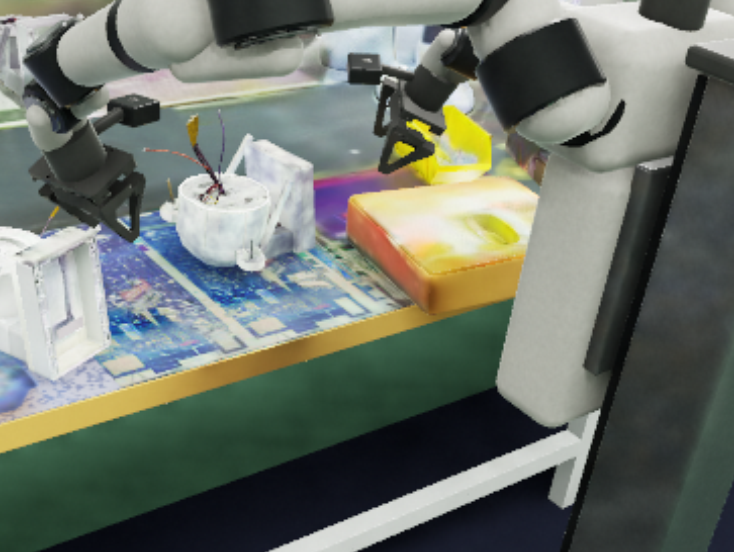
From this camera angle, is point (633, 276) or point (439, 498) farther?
point (439, 498)

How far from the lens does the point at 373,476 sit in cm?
236.7

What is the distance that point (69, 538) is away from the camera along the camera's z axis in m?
2.083

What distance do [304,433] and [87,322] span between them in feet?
3.972

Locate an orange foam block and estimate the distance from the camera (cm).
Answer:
[435,229], 156.8 cm

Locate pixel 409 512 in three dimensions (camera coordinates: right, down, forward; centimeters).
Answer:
(7.5, 41.8, 200.7)

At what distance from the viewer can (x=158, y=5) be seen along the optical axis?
2.680ft

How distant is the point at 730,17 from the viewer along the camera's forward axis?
1088mm

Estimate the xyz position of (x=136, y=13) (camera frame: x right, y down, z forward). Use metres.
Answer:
(-0.168, -0.192, 0.831)

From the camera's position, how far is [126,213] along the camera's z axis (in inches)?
64.51

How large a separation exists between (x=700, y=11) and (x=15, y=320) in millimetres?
785

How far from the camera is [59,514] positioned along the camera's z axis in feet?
7.009

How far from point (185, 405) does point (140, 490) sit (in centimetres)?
30.8

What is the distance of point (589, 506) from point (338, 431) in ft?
4.417

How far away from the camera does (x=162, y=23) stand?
0.819 metres

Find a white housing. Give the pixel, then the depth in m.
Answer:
[65,322], 1.284 m

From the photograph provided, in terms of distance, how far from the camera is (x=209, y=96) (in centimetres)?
210.6

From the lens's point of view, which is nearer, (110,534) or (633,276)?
(633,276)
